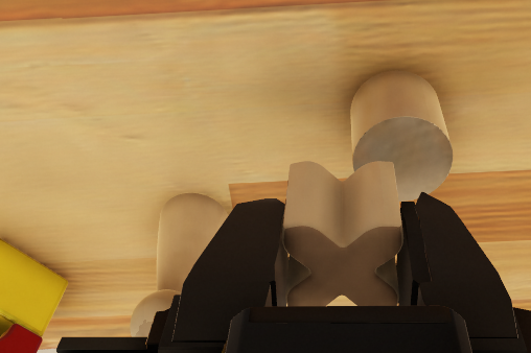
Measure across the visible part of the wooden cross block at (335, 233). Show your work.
Real size ≈ 2.4 cm
Edges: (282, 233), (403, 233)
Size in pixels = 403 − 282 = 121 px
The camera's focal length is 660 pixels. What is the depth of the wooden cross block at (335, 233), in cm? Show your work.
Depth = focal length × real size ÷ size in pixels = 660 × 2.4 ÷ 121 = 13.1 cm
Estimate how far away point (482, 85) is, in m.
0.209
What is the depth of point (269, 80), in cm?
20.8
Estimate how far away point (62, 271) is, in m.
0.252
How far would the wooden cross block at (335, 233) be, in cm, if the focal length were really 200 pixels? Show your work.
Depth = focal length × real size ÷ size in pixels = 200 × 2.4 ÷ 121 = 4.0 cm
